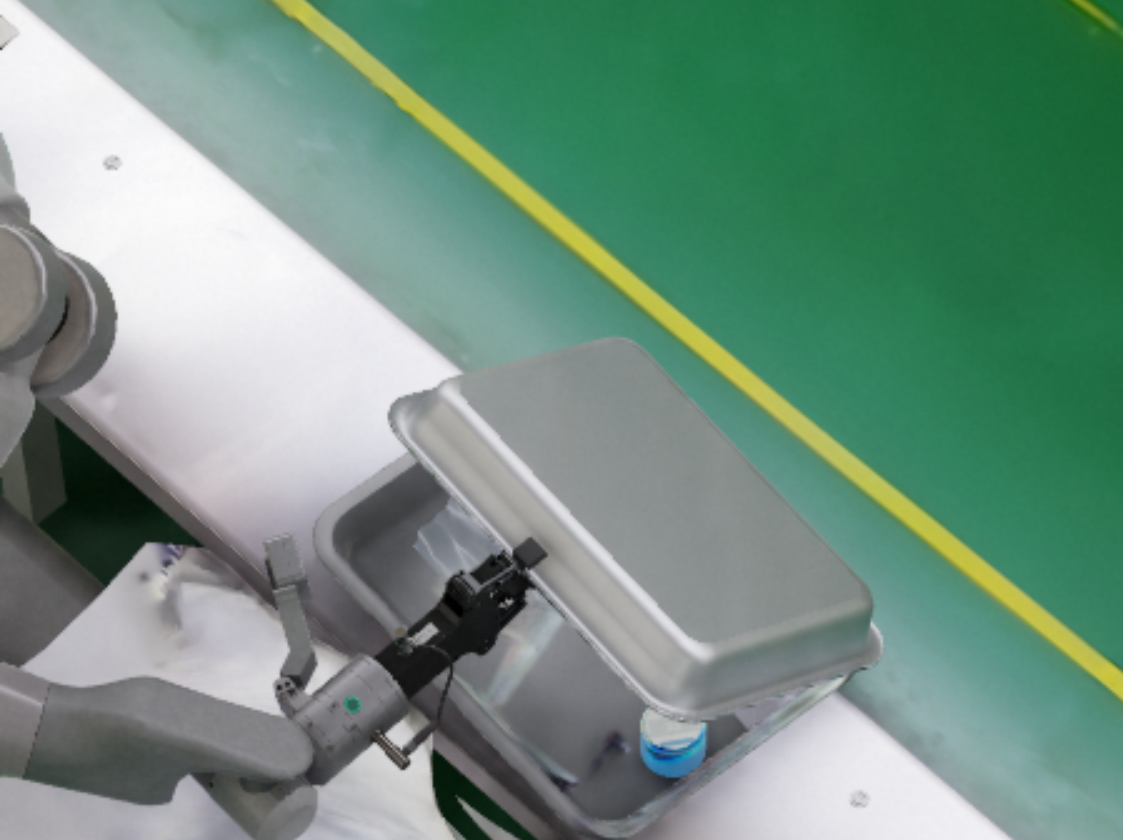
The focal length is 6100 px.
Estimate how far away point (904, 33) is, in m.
5.017
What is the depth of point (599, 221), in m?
4.905
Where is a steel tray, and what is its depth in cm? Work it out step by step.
Location: (604, 508)
Edge pixels: (495, 365), (799, 692)
Size in pixels = √((799 - 495)² + (692 - 365)²) = 446 px
Real size ≈ 33.9 cm
Depth = focal length × real size / size in pixels = 6100 × 33.9 / 446 = 463.7 cm
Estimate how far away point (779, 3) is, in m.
5.031
